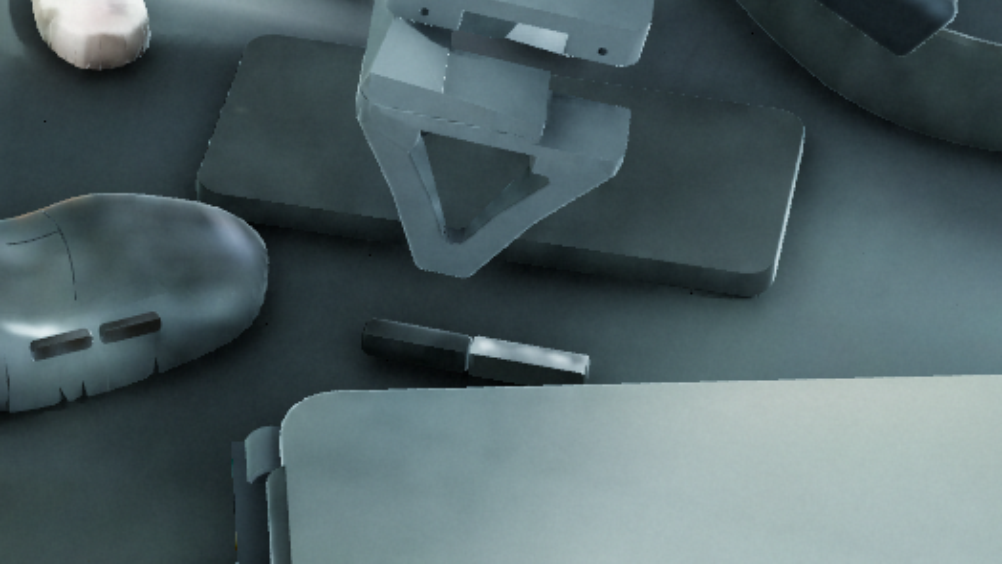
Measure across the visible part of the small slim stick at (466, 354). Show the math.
Actual span ≈ 6.2 cm
Opposite edges: (361, 335), (588, 376)
Apparent span = √((588 − 361)² + (376 − 335)²) = 231 px
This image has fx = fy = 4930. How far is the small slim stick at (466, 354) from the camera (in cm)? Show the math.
Depth = focal length × actual span ÷ apparent span = 4930 × 6.2 ÷ 231 = 132.3 cm
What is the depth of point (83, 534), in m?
1.261
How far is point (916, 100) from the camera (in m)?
1.409
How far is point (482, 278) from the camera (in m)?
1.353
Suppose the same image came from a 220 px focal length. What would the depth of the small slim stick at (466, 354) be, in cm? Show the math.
Depth = focal length × actual span ÷ apparent span = 220 × 6.2 ÷ 231 = 5.9 cm
